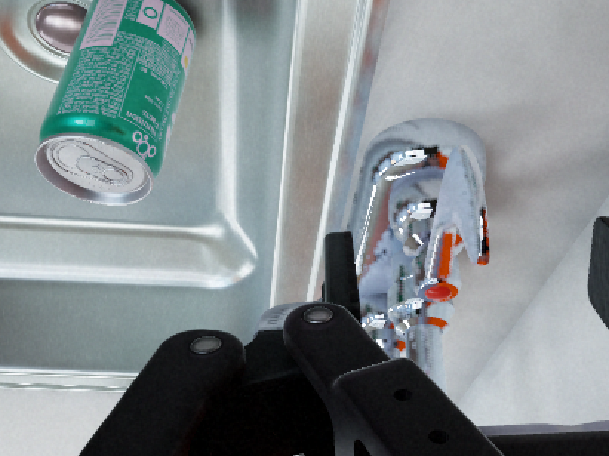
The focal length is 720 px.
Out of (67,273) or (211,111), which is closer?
(211,111)

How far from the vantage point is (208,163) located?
0.496m

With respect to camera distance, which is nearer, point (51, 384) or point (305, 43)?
point (305, 43)

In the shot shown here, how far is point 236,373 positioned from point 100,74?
0.834 ft

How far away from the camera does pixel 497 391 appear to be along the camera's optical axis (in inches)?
19.00

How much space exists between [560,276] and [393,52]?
18.6 cm

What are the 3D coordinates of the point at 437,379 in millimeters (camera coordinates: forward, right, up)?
(309, 57, -65)

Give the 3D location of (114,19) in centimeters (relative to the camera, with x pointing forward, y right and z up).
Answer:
(35.4, -9.2, 10.1)

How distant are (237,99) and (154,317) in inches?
8.03

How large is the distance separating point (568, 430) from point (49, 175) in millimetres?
303

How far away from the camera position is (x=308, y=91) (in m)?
0.285

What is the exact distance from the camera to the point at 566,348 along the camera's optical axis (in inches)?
14.87

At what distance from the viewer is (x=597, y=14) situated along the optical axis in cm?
25.0

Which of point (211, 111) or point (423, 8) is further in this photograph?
point (211, 111)

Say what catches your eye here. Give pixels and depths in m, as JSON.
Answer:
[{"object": "hot handle", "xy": [440, 224], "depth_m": 0.244}, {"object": "can", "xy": [128, 128], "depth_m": 0.327}]

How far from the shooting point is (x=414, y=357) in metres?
0.316

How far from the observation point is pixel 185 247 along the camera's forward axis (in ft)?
1.865

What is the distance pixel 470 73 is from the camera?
0.904ft
